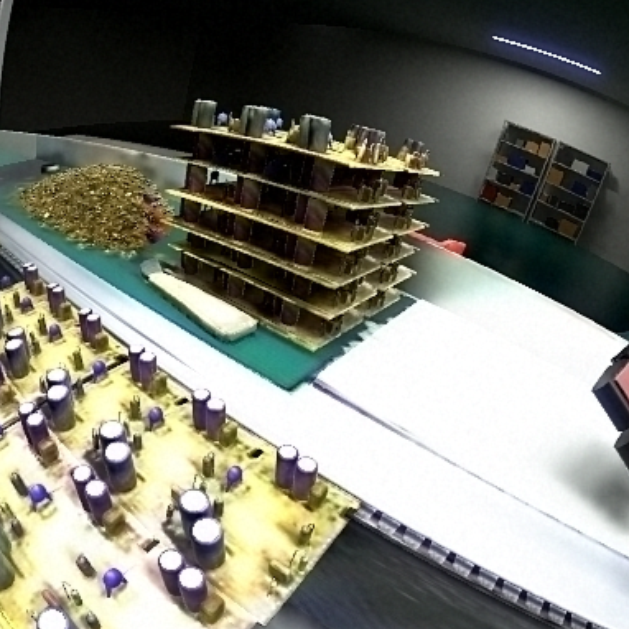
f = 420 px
> Is it more than 14 inches from the camera to the surface at (404, 506)?
no
> For my depth test, please say which of the surface at (507, 582) and the cream flat brush seen at (226, 315) is the farther object.
For the surface at (507, 582) versus the cream flat brush seen at (226, 315), the deeper object is the cream flat brush seen at (226, 315).
> Are the camera and the surface at (484, 540) separated by more than 3 inches?
yes
